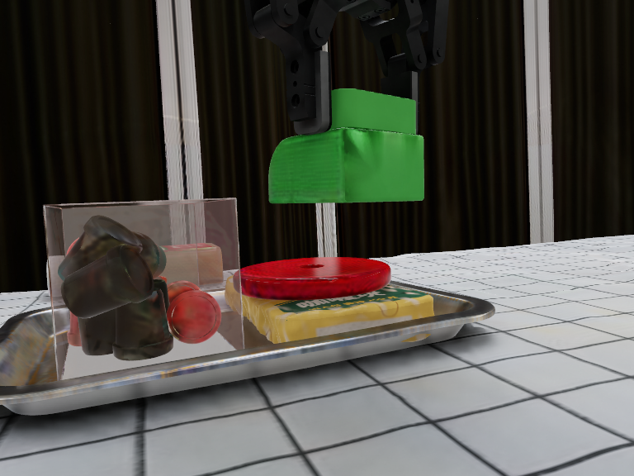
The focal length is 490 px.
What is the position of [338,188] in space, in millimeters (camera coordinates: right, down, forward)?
(11, -24, 233)

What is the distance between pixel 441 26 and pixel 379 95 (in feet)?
0.26

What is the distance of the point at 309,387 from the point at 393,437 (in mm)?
53

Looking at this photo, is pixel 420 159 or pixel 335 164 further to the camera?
pixel 420 159

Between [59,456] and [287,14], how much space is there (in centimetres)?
19.2

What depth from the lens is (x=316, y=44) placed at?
227mm

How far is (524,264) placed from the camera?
0.54 meters

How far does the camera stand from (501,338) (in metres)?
0.26

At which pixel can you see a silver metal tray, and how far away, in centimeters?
[27, 378], 22.8 centimeters

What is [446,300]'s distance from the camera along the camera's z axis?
0.967 ft

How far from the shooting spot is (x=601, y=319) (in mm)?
287

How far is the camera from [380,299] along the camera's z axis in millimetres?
252

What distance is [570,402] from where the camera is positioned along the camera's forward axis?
0.18 meters

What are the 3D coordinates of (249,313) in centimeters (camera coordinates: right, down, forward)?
(-4.1, 4.7, 29.9)

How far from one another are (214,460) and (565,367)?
0.15m

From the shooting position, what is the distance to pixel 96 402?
0.630 ft

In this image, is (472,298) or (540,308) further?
(540,308)

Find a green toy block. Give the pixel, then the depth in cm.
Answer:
[355, 152], 23.5 cm

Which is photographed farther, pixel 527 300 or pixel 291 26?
pixel 527 300

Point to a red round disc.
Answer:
[309, 286]
